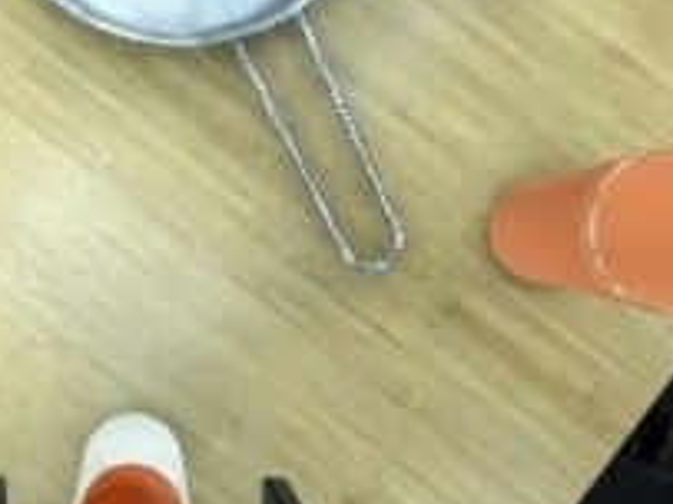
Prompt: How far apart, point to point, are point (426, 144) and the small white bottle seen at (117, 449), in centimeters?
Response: ~13.8 cm

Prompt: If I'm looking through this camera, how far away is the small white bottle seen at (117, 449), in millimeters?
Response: ~158 mm

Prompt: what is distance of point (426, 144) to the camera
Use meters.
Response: ~0.219 m

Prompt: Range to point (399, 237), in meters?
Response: ~0.198 m

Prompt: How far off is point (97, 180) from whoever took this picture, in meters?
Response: ~0.184 m

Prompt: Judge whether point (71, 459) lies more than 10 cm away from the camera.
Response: yes

